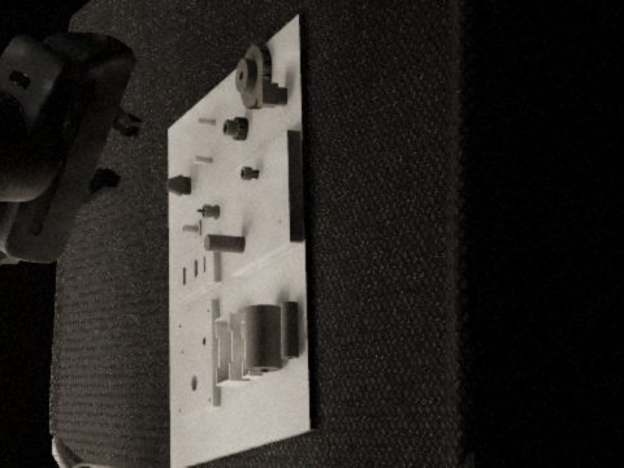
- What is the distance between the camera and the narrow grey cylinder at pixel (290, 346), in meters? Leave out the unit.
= 1.46
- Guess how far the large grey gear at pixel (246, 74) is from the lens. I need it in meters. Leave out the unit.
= 1.58
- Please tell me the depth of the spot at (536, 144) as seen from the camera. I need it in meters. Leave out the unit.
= 1.23
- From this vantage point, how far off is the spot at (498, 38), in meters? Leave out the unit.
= 1.23
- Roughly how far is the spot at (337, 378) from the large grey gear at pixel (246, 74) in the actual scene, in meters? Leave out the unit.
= 0.34
